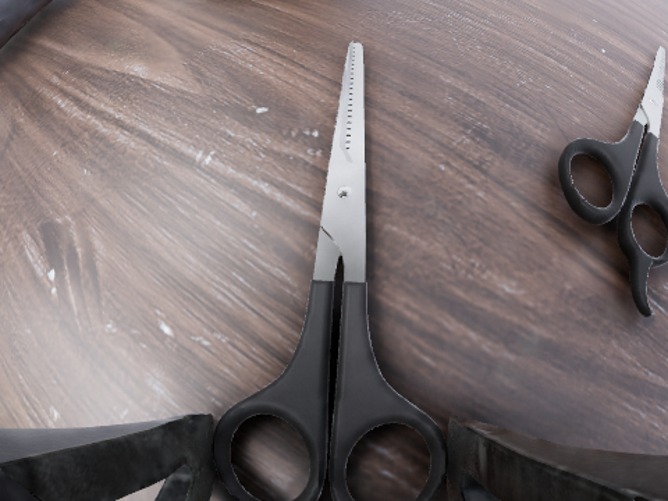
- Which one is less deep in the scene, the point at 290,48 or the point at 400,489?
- the point at 400,489
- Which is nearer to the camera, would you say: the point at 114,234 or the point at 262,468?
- the point at 262,468
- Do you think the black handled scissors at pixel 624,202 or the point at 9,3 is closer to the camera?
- the black handled scissors at pixel 624,202
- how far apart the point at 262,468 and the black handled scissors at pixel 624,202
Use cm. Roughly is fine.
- ~13 cm
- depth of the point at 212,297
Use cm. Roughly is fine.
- ~9 cm
